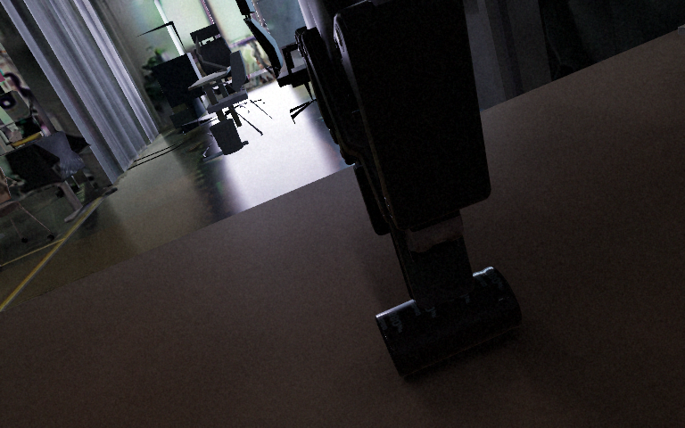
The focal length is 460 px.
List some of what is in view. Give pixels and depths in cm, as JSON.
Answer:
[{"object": "small dark cylinder", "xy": [482, 307], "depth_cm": 20.4}]

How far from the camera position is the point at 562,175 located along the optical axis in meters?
0.333

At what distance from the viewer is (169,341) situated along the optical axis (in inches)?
12.77

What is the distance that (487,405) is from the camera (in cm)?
18.9

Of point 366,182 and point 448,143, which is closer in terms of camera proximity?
point 448,143

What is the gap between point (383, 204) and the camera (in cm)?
14.3

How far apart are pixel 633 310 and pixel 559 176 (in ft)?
0.490

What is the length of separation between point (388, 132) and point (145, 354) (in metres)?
0.281

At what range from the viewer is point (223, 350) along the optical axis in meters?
0.290

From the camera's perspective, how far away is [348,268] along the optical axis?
32.4 cm

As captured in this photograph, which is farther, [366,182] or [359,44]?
[366,182]

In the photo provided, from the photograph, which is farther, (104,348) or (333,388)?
(104,348)

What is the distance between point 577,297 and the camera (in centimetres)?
22.4

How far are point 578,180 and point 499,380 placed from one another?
18.1cm

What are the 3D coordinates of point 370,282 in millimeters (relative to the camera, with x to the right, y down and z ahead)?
(18, 44, 299)

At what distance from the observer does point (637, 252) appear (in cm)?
23.6

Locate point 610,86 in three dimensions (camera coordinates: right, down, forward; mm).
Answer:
(264, -126, 454)
